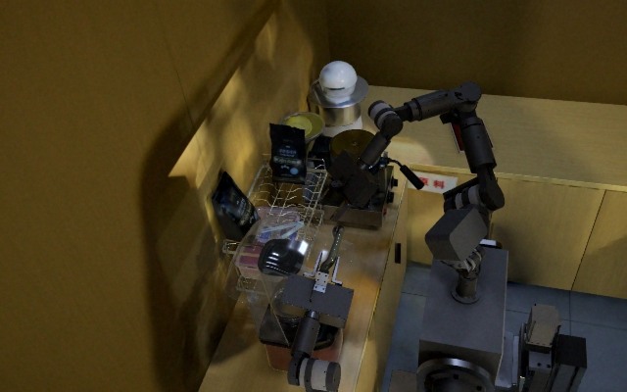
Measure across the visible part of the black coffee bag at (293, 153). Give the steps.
Real size ≈ 11.9 cm
Opposite edges: (271, 153), (306, 154)
Size in pixels = sqrt((306 - 271)^2 + (154 - 153)^2) = 35 px
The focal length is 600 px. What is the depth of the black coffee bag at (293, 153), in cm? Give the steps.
Distance from the camera = focal length * real size / size in pixels = 600 * 11.9 / 35 = 204.0 cm
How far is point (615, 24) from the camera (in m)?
2.365
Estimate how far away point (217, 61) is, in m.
1.663
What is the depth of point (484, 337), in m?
1.267
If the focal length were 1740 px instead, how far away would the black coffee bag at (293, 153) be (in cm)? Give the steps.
Distance from the camera = focal length * real size / size in pixels = 1740 * 11.9 / 35 = 591.6 cm
